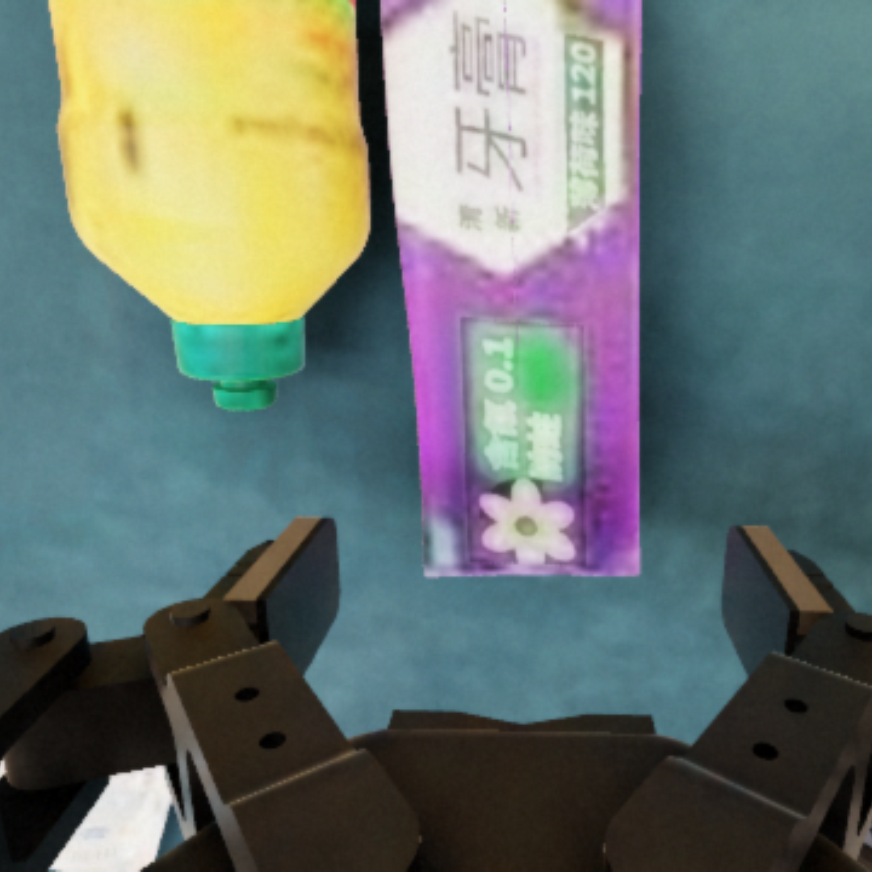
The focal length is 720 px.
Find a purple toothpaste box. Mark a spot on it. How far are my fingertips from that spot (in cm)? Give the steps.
Where the fingertips would meet: at (531, 557), depth ≈ 15.2 cm
Purple toothpaste box: at (548, 439), depth ≈ 16.7 cm
Forward = object depth - fingertip depth = 16.7 - 15.2 = 1.5 cm
Right of the fingertips ≈ 0.4 cm
Down from the fingertips ≈ -2.5 cm
Distance = √(forward² + right² + down²) = √(1.5² + 0.4² + (-2.5)²) = 2.9 cm
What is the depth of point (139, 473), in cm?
21.5
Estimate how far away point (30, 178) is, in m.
0.192
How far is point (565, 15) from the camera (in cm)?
14.3
